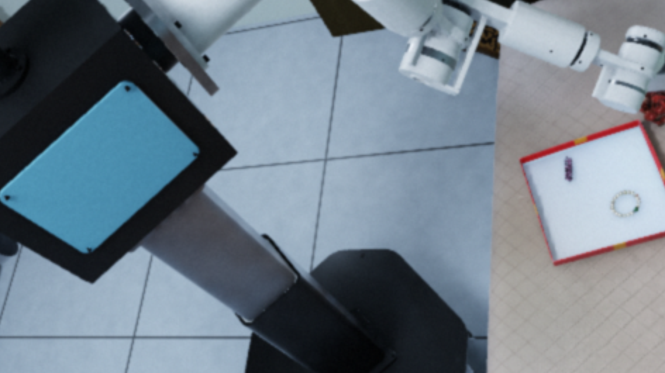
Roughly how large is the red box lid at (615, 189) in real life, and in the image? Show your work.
Actual span ~ 26.8 cm
Endpoints: (538, 215), (664, 174)
Apparent span = sqrt((664 - 538)**2 + (215 - 174)**2) = 133 px
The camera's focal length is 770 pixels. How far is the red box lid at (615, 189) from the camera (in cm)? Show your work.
Distance from the camera = focal length * actual span / apparent span = 770 * 26.8 / 133 = 155.2 cm
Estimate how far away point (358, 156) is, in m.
2.446
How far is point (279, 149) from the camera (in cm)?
258.3
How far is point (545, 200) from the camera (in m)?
1.704
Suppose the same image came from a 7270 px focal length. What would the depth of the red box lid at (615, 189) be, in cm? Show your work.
Distance from the camera = focal length * actual span / apparent span = 7270 * 26.8 / 133 = 1464.9 cm
